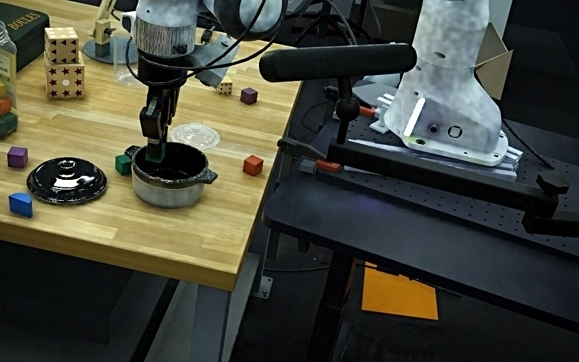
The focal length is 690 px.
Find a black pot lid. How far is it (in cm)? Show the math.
Pixel: (70, 185)
Edges: (26, 180), (106, 180)
Size in the image = 106 - 26 = 80 px
Actual size ≈ 12.4 cm
Depth = focal length * actual size / size in the image = 690 * 12.4 / 80 = 107.0 cm
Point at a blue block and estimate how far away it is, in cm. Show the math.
Pixel: (25, 202)
Edges: (20, 193), (20, 214)
Size in the image = 214 - 193 = 21 px
Actual size ≈ 3.3 cm
Depth = focal length * actual size / size in the image = 690 * 3.3 / 21 = 108.4 cm
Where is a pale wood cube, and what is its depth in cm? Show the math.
Pixel: (70, 86)
Edges: (44, 74), (84, 74)
Size in the image = 84 - 44 = 40 px
Actual size ≈ 7.5 cm
Depth = focal length * actual size / size in the image = 690 * 7.5 / 40 = 129.4 cm
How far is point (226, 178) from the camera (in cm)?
122.1
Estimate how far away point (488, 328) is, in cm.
210.5
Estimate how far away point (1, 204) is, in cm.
106.3
